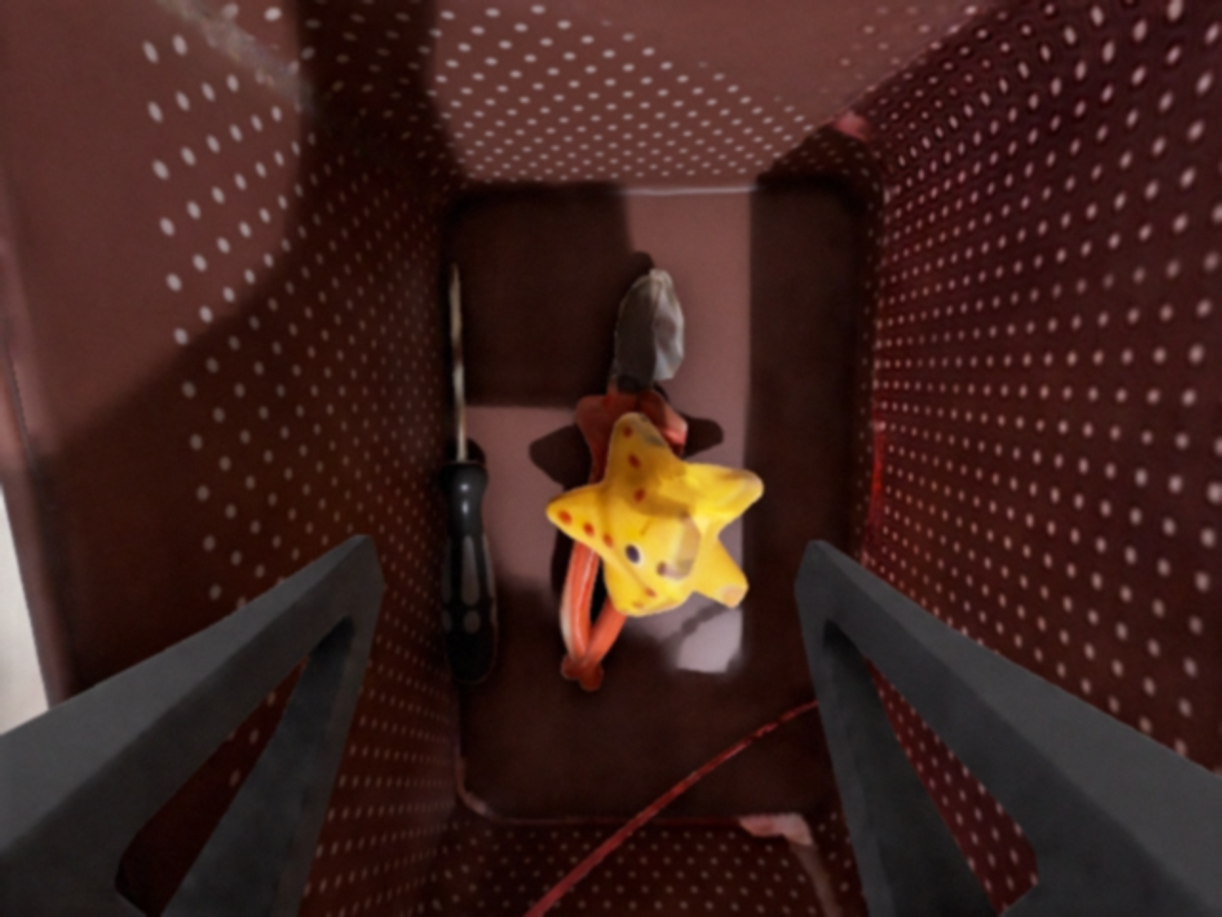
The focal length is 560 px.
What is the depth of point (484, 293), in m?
0.216
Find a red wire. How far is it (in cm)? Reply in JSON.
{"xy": [669, 795], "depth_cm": 18.7}
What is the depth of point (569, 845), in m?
0.225
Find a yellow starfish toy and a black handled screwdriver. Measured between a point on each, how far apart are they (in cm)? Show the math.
Yellow starfish toy: at (661, 520), depth: about 17.2 cm
Black handled screwdriver: at (463, 631), depth: about 20.9 cm
Gap across the image: about 8.3 cm
Depth gap = 20.9 - 17.2 = 3.7 cm
Distance = sqrt(gap across the image^2 + depth gap^2) = sqrt(8.3^2 + 3.7^2) = 9.1 cm
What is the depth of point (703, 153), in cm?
18.4
